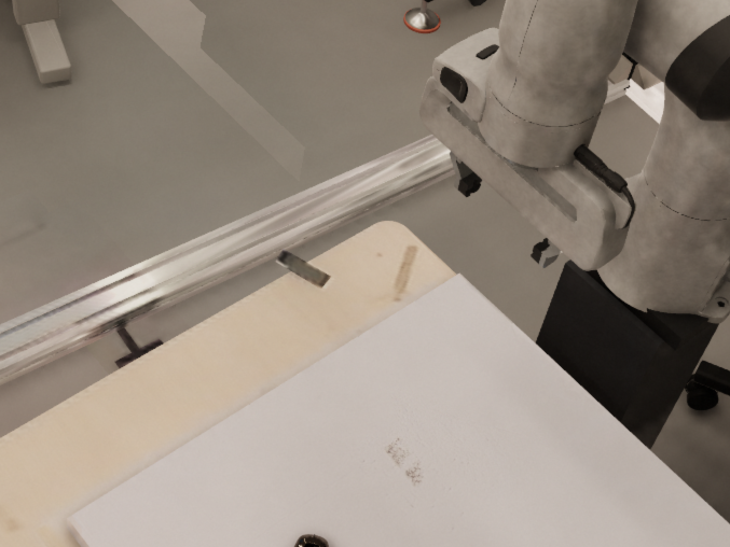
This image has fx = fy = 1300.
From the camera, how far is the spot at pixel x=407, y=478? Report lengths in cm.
126
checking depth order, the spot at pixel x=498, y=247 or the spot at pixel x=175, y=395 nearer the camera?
spot at pixel x=175, y=395
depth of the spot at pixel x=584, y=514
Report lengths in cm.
126
